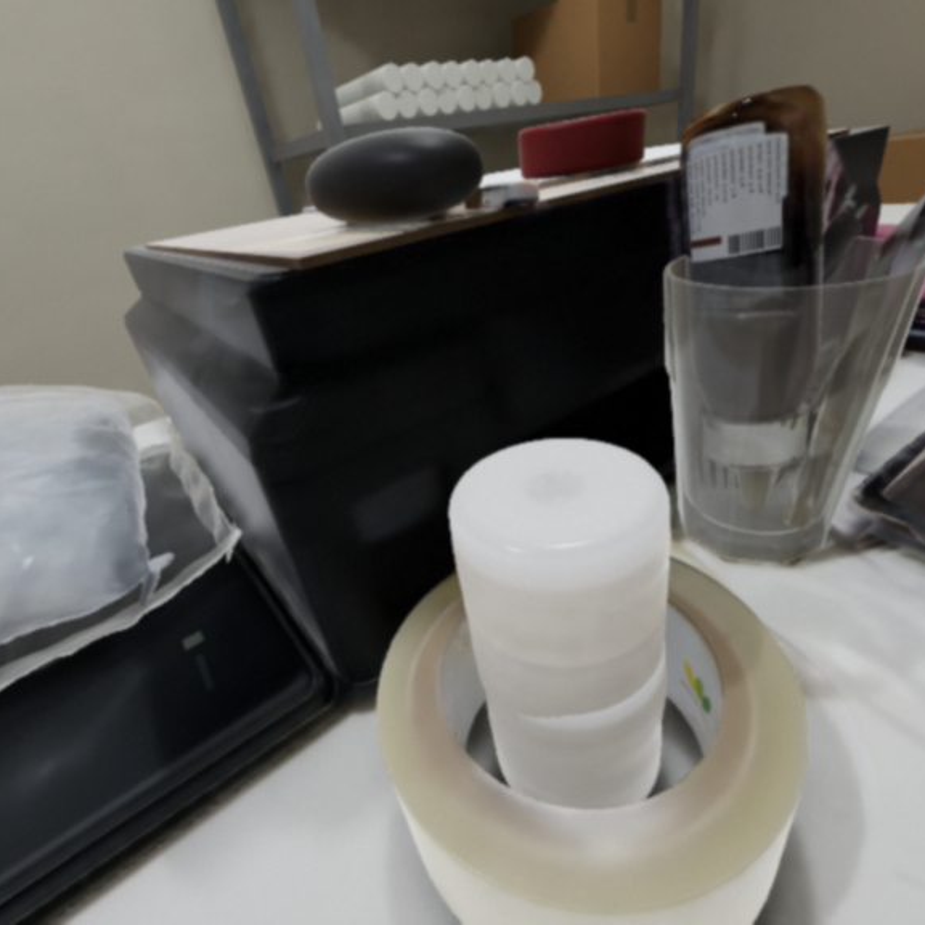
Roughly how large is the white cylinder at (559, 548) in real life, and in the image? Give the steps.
Actual size ≈ 5.8 cm
Endpoints: (559, 438), (559, 666)
Size in the image = 666 - 438 = 228 px
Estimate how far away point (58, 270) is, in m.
1.19
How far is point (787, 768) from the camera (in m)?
0.12
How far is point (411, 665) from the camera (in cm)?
15.6
